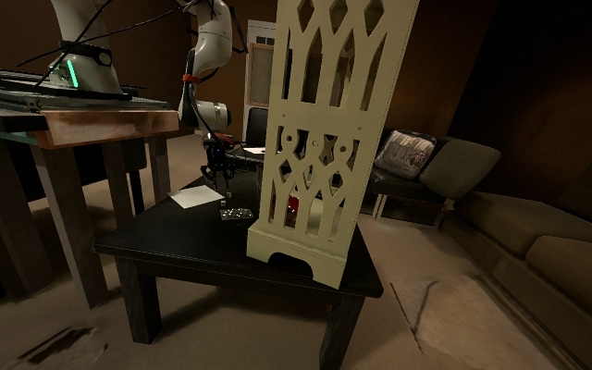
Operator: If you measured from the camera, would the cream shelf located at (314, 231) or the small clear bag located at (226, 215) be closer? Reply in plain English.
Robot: That would be the cream shelf.
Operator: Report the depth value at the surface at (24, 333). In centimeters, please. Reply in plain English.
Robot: 72.0 cm, roughly.
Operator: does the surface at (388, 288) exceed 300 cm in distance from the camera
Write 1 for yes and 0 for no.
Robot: 0
